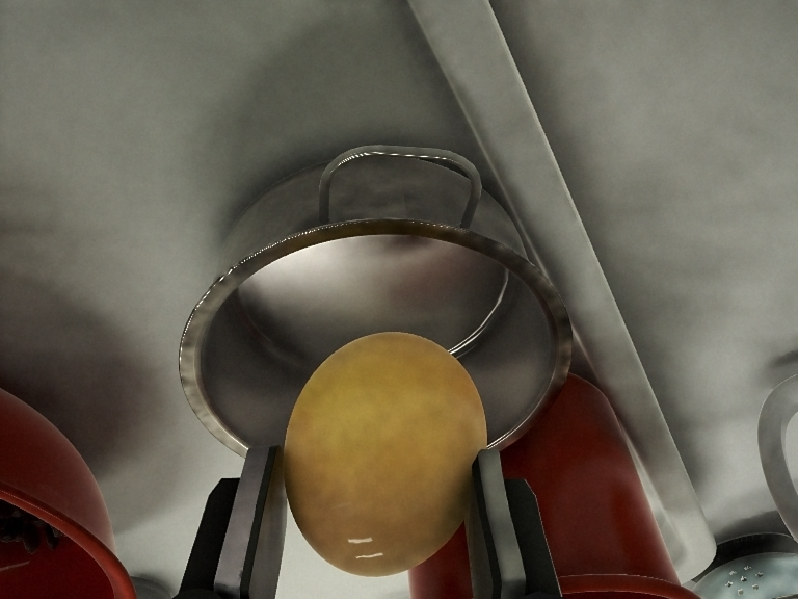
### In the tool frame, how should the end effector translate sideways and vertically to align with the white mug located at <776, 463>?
Right: 130 mm and down: 50 mm.

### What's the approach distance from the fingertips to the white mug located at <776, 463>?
55 mm.

